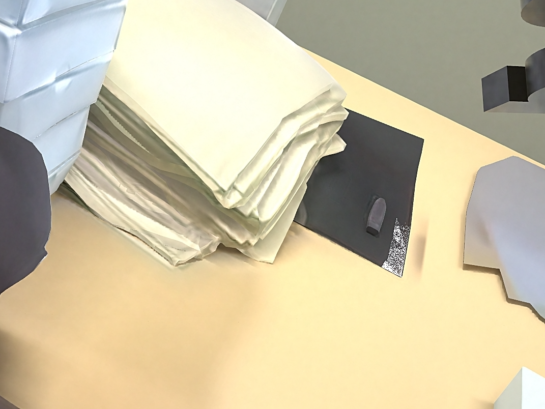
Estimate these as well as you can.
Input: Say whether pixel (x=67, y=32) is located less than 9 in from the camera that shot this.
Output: No.
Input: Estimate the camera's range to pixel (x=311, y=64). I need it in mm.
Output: About 740 mm.
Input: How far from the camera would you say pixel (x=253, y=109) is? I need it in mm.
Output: About 573 mm.
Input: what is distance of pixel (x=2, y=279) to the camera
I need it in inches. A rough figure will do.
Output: About 13 in.
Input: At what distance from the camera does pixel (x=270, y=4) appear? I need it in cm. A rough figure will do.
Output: About 82 cm.
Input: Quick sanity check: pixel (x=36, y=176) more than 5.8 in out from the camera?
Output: Yes.
